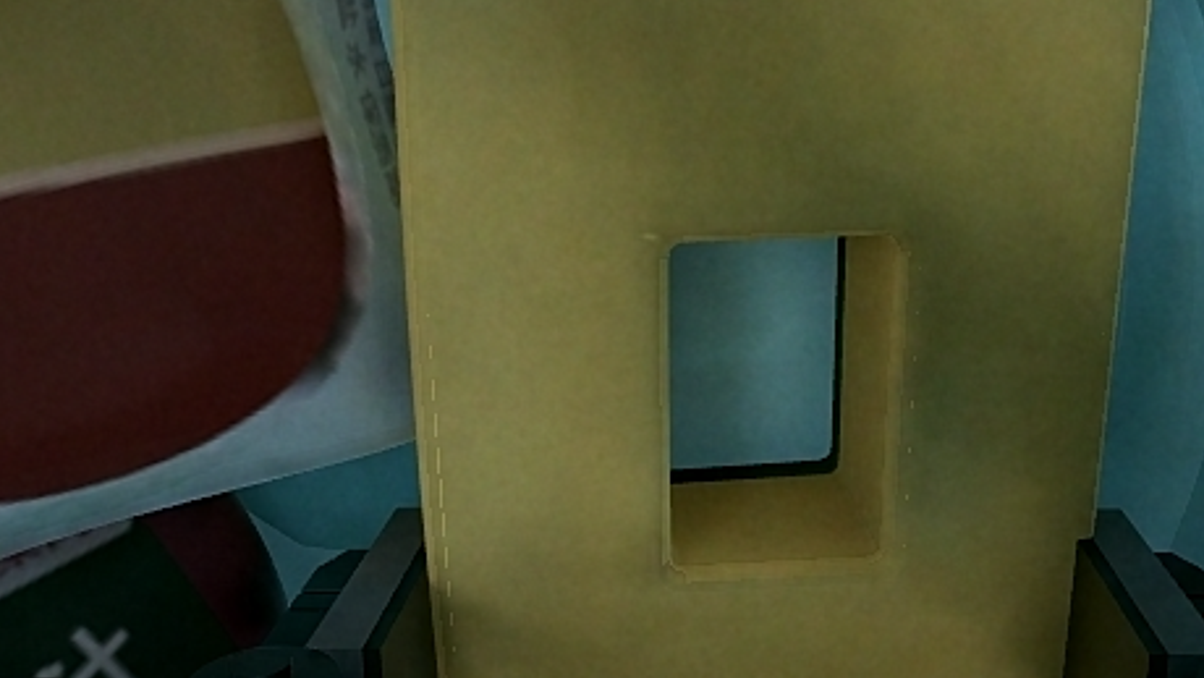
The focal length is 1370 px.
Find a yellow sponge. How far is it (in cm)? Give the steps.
Pixel: (930, 632)
Opposite edges: (411, 375), (1112, 361)
Size in pixels = √((1112 - 411)² + (375 - 361)²) = 701 px
Actual size ≈ 6.6 cm
Depth = focal length × actual size / size in pixels = 1370 × 6.6 / 701 = 12.9 cm
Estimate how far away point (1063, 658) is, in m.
0.143
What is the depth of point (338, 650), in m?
0.117
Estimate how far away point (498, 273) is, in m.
0.120
